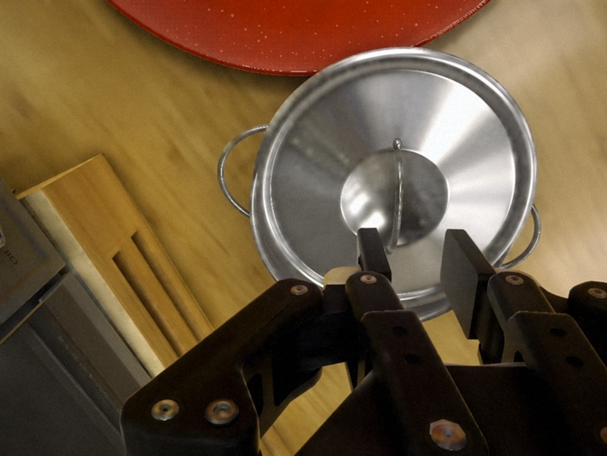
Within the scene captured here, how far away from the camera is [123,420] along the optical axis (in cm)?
8.1

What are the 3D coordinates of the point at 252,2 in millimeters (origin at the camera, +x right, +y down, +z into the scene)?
(-23, -102, 217)

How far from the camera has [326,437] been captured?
0.263 feet

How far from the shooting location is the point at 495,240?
0.218 meters

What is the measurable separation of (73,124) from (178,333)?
0.126 meters

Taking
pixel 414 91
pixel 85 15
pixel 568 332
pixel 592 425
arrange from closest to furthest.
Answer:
1. pixel 592 425
2. pixel 568 332
3. pixel 414 91
4. pixel 85 15

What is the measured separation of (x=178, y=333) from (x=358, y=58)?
169mm

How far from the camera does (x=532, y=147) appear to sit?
195 millimetres

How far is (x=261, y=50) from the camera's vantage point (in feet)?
0.718

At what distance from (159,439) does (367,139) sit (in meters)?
0.144

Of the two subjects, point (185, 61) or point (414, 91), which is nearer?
point (414, 91)

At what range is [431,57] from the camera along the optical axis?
0.181 metres

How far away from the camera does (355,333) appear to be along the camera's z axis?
125 millimetres

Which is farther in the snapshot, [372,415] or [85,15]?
[85,15]

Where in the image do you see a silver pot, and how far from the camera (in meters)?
(262, 247), 0.220 meters

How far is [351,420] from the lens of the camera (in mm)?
84

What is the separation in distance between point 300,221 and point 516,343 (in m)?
0.126

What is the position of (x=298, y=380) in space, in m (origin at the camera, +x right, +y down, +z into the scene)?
(-0.001, 0.039, 0.124)
